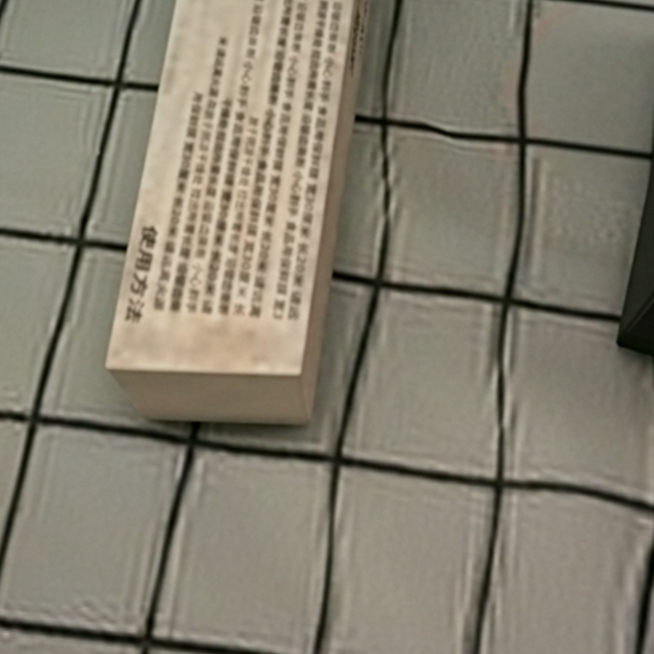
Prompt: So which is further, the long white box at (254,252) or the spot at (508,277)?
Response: The spot at (508,277)

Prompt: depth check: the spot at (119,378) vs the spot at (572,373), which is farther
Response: The spot at (572,373)

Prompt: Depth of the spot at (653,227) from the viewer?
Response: Around 9.7 inches

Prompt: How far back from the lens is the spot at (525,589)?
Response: Around 9.3 inches

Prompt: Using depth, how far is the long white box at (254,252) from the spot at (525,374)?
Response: Around 3.0 inches

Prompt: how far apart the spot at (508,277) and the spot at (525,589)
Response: Around 3.1 inches

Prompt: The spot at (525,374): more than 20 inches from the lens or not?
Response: No

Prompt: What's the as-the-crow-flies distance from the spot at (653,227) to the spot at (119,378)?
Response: Around 5.1 inches

